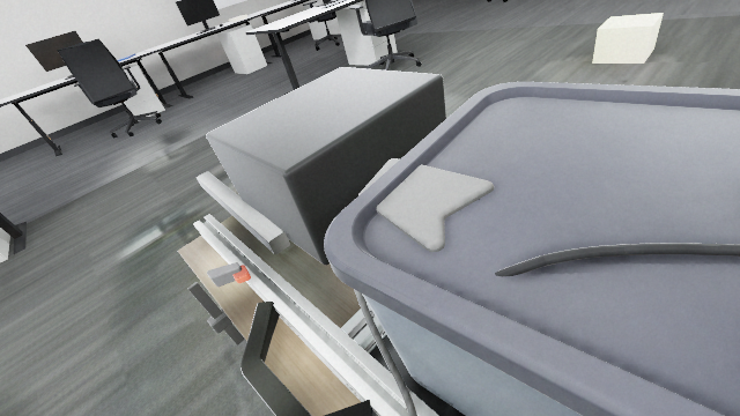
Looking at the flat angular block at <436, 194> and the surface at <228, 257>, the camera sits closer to the flat angular block at <436, 194>.
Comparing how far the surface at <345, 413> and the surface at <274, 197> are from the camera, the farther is the surface at <274, 197>.
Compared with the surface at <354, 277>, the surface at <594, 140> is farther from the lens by 0.074 m.
